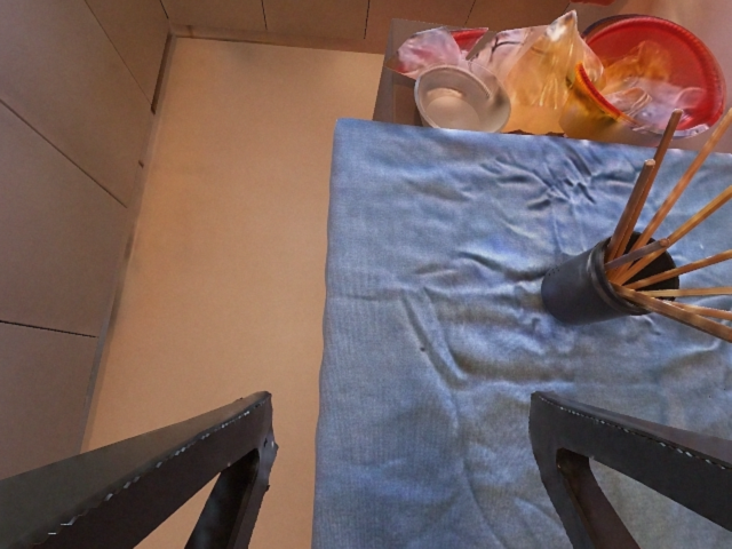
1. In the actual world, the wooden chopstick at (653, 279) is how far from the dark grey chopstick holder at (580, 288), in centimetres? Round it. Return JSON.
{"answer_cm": 6}
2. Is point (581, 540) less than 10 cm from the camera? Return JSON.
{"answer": true}
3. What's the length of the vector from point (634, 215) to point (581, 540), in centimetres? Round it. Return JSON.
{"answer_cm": 33}
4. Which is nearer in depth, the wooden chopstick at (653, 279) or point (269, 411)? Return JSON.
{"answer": "point (269, 411)"}
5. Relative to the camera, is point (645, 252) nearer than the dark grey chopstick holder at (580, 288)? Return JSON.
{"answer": true}
